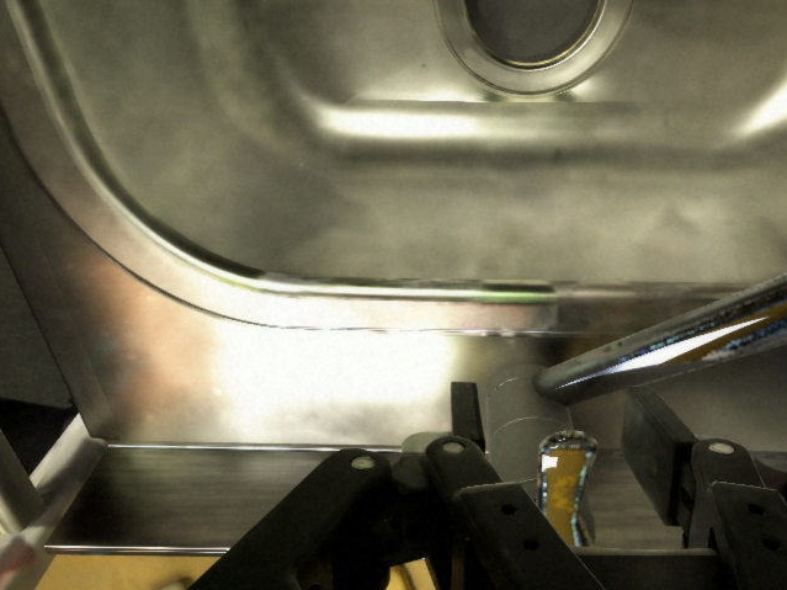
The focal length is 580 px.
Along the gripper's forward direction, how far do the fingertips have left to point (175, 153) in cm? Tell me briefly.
15.0 cm forward.
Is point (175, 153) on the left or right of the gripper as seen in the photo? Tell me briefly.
Going by the photo, left.
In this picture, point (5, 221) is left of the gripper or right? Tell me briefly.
Hmm, left.
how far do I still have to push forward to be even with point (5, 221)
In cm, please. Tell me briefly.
Still 11.3 cm.
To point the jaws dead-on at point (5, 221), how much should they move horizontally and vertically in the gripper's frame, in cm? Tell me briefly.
Shift 22.8 cm left and 4.6 cm up.
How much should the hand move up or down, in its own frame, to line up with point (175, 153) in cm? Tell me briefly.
Looks like 7.7 cm up.
